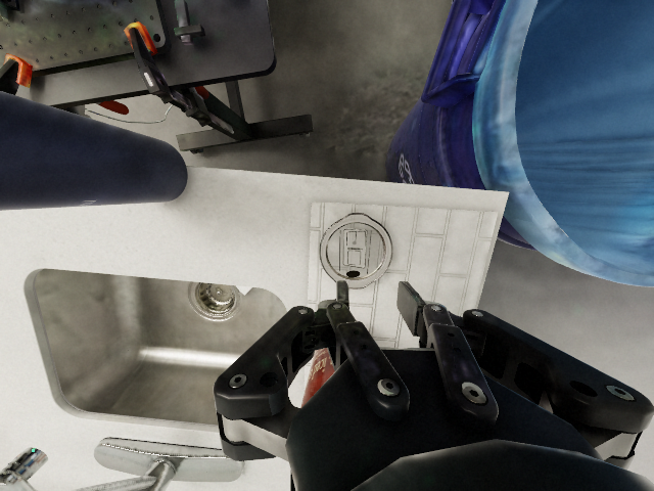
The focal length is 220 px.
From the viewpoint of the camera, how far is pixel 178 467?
0.358 m

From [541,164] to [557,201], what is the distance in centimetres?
17.6

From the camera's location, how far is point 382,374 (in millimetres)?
71

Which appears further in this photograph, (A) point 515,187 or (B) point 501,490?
(A) point 515,187

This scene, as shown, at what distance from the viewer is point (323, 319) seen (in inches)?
4.62

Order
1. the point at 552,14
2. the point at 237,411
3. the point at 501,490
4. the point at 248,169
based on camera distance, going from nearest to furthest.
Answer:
the point at 501,490
the point at 237,411
the point at 552,14
the point at 248,169

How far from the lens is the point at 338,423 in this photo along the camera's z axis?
0.061 metres

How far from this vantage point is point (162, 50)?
0.343 m

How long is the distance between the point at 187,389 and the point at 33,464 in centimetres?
25.6

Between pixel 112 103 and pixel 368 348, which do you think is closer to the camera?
pixel 368 348

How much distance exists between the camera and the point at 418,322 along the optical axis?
12.9 cm

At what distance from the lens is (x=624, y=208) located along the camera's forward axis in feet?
1.476

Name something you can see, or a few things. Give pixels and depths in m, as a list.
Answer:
- dark blue bottle [97, 151]: 0.163 m

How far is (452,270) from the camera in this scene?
274 mm

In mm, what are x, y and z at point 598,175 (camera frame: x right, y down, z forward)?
(680, -175, 549)

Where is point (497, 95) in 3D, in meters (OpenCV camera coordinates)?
(0.202, -0.178, 0.260)

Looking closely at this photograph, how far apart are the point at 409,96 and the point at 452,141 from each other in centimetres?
80.0

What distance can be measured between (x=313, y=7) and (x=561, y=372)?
4.506ft
